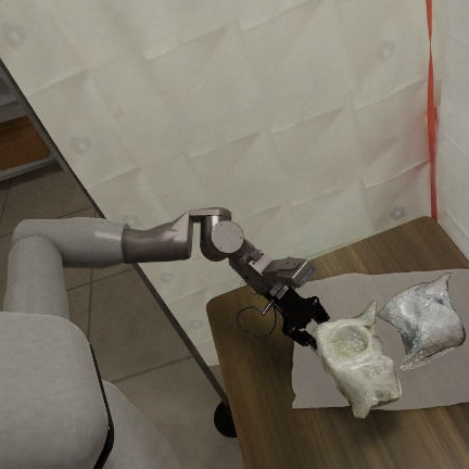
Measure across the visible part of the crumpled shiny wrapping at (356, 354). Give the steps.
Physical size ≈ 17.0 cm
Edges: (341, 318), (379, 406)
Size in the image = √((379 - 341)² + (406 - 318)²) = 96 px
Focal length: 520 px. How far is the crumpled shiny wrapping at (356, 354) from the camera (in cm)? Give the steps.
Distance from the camera = focal length × physical size / size in the image = 520 × 17.0 / 96 = 92.1 cm
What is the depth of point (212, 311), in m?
1.239
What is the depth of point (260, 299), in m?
1.230
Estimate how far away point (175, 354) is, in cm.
209.8
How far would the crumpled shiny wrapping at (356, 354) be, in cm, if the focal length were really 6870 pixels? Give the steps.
Distance from the camera = focal length × physical size / size in the image = 6870 × 17.0 / 96 = 1216.6 cm
